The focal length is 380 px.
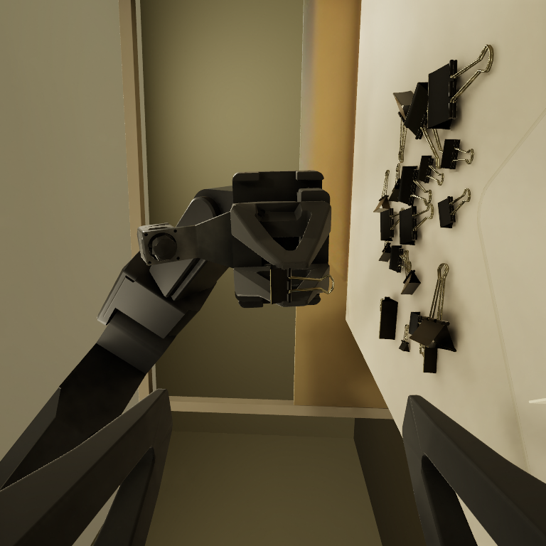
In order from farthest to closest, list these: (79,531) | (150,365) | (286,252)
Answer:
1. (150,365)
2. (286,252)
3. (79,531)

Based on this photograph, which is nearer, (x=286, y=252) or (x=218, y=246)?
(x=286, y=252)

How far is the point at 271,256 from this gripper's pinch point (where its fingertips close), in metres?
0.109

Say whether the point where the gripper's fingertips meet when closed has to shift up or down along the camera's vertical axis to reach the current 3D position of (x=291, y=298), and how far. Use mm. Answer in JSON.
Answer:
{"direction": "up", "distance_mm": 24}

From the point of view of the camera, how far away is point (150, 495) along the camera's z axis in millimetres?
93

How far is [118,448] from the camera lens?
76 millimetres

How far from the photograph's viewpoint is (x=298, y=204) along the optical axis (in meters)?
0.256

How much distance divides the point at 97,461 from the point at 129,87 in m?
1.021

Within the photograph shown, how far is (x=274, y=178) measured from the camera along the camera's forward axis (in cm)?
27.5

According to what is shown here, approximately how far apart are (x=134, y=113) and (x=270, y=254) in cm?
87.8

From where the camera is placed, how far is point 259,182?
276 millimetres

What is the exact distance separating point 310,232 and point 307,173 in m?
0.061

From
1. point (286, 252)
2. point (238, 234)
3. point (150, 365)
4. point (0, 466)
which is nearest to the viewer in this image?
point (286, 252)

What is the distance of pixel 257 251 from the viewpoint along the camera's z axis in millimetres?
222

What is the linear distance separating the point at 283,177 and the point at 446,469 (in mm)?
226

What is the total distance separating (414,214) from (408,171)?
0.051 metres

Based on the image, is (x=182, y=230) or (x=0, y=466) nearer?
(x=182, y=230)

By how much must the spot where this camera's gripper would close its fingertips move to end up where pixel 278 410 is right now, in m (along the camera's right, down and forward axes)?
(0.011, 0.335, 0.934)

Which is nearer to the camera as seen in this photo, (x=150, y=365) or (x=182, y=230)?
(x=182, y=230)

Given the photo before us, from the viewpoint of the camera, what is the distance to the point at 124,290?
0.475 meters

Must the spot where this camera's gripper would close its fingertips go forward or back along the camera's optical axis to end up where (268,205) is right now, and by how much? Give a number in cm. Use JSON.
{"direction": "forward", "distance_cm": 14.8}

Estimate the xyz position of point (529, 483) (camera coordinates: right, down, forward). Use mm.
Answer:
(42, 35, 63)

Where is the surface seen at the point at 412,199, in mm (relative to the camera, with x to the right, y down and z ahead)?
(162, -86, 446)

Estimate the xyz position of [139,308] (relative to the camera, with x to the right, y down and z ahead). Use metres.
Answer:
(-0.171, 0.046, 0.491)

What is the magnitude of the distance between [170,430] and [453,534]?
0.243 feet

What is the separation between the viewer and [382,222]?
0.549 meters

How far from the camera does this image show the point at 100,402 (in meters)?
0.500
